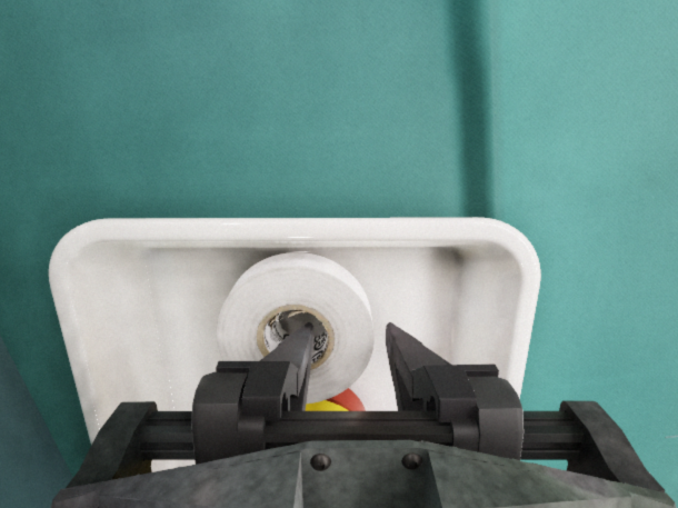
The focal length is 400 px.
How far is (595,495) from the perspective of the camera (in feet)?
0.299

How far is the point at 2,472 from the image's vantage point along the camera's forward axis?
242mm

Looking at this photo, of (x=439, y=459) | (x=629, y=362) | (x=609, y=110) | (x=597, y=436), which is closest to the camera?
(x=439, y=459)

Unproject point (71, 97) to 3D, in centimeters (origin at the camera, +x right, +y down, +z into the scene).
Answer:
(-13.1, -7.7, 19.9)

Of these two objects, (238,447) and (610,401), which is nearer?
(238,447)

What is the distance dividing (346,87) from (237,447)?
0.534ft

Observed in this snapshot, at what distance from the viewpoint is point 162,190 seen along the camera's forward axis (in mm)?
214

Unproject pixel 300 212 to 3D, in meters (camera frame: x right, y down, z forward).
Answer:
(-0.021, -0.022, 0.218)

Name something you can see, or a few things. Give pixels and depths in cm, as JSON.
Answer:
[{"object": "white tape roll", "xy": [305, 292], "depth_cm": 18.7}]

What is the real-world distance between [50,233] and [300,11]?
0.177 meters

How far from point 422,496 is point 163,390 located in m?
0.200

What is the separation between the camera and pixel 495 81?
185 mm

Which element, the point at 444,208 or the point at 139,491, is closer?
the point at 139,491

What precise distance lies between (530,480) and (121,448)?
0.105 m

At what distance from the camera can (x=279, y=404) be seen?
120 millimetres

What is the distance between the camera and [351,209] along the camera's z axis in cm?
21.7

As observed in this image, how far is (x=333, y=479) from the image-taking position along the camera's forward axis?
9.5 centimetres

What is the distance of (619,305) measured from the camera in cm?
22.2
